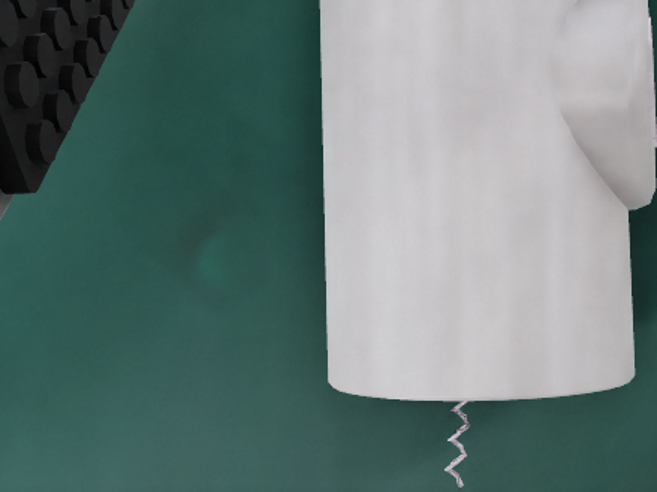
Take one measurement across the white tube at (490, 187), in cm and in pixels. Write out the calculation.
Real span ≈ 4.6 cm
Opposite edges: (324, 192), (655, 184)
Span in the image = √((655 - 324)² + (192 - 184)²) = 331 px
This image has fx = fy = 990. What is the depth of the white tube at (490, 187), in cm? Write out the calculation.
Distance = focal length · real span / span in the image = 990 · 4.6 / 331 = 13.8 cm
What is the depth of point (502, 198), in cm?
12.7
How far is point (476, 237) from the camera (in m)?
0.127
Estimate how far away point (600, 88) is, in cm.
12.9
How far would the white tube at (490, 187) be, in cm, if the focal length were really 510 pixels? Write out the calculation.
Distance = focal length · real span / span in the image = 510 · 4.6 / 331 = 7.1 cm
